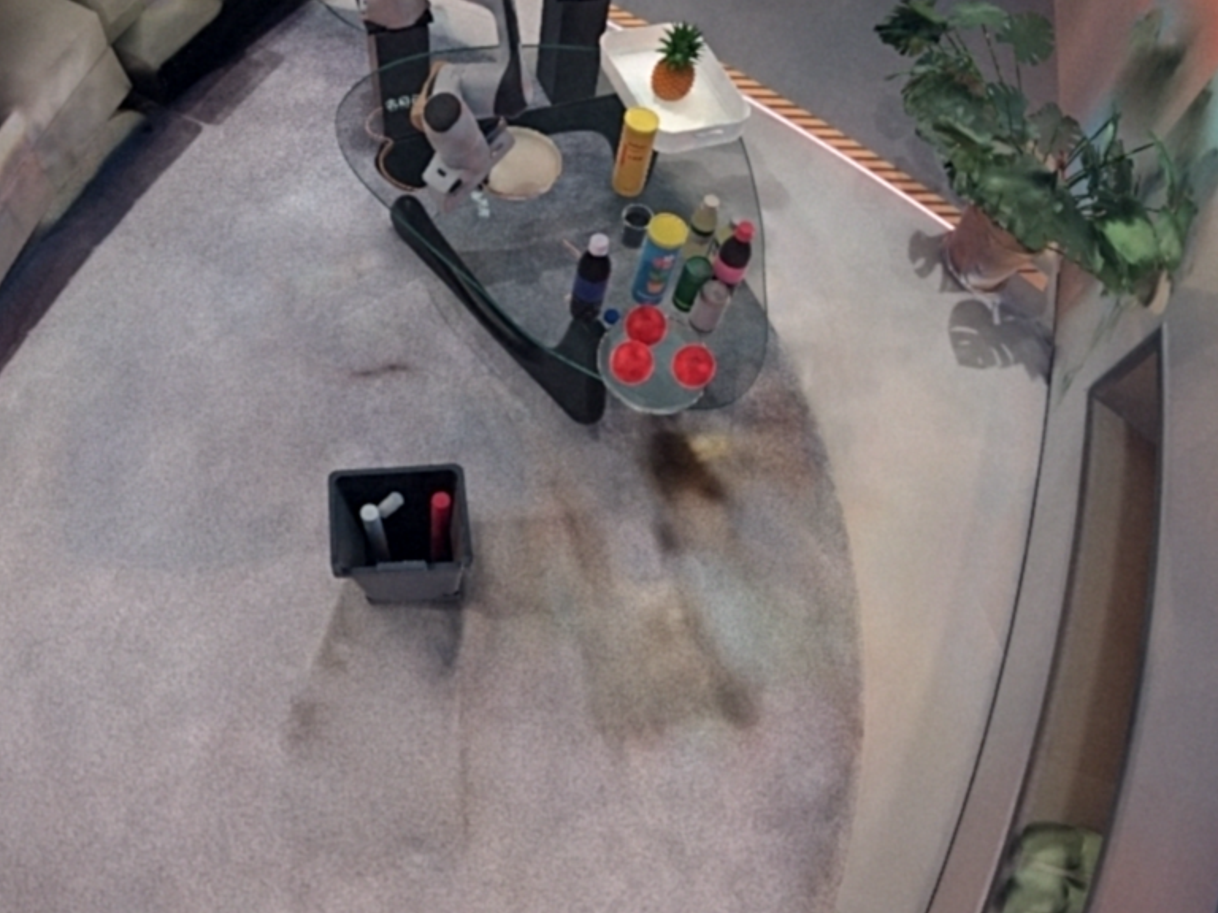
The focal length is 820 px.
Input: Please tell me the depth of the potted plant as seen from the camera.
Output: 5.4 feet
Input: Tell me the distance between the camera and the black litter bin.
Output: 5.4 feet
Input: the black litter bin how wide
Output: 0.8 feet
Input: What is the Euclidean distance between the black litter bin at 424,544 and the blue tea caddy at 663,263?
Output: 2.5 feet
Input: From where this photo was taken, how far away is the yellow tea caddy at 639,126?
Output: 5.0 feet
